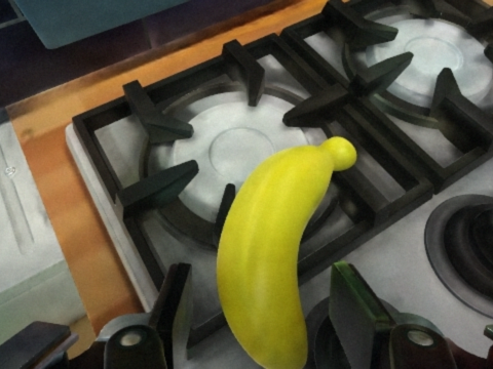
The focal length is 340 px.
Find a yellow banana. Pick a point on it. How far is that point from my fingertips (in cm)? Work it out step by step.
Where the fingertips would meet: at (260, 281), depth ~ 12.5 cm
Yellow banana: at (272, 316), depth ~ 10.1 cm
Forward = object depth - fingertip depth = 10.1 - 12.5 = -2.4 cm
Right of the fingertips ~ 0.2 cm
Down from the fingertips ~ 0.3 cm
Total distance = sqrt(forward**2 + right**2 + down**2) = sqrt((-2.4)**2 + 0.2**2 + 0.3**2) = 2.4 cm
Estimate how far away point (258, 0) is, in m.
0.27
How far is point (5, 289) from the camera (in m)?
0.17
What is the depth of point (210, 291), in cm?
15.0
